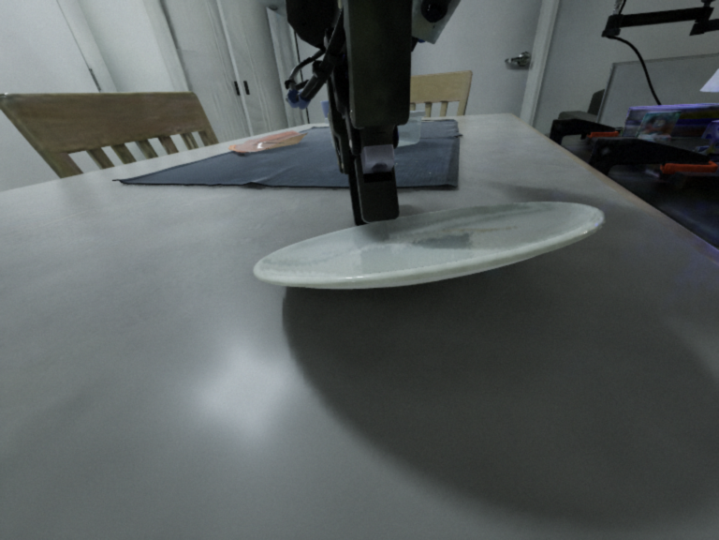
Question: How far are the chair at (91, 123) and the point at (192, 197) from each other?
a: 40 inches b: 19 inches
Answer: b

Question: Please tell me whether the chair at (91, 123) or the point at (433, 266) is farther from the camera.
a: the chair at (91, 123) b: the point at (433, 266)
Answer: a

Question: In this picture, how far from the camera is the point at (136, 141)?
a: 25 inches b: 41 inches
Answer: a

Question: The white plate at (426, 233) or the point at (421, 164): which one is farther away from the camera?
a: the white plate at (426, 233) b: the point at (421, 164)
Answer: b

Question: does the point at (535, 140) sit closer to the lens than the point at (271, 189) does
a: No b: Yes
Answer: a

